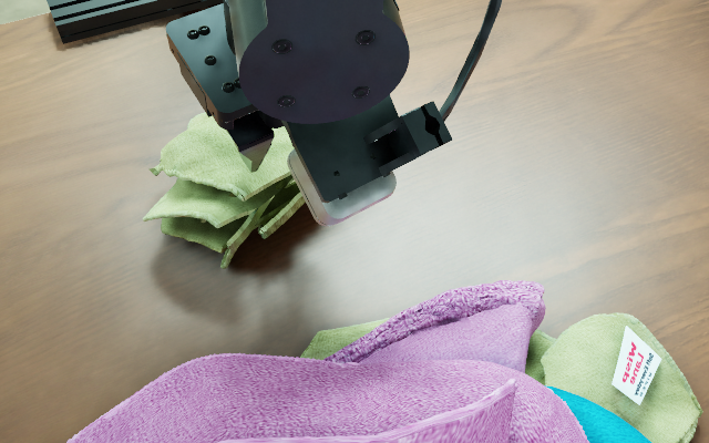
From where the picture was taken, point (336,186) is about 0.299 m away.
From the lens, point (512,133) is about 0.534 m away.
Between point (533,81) and point (365,201), the one more in the foreground is point (365,201).
The depth of point (559,26) is 0.628 m.
The real-world distance between point (365,201) and point (533,81) is approximately 0.324 m.
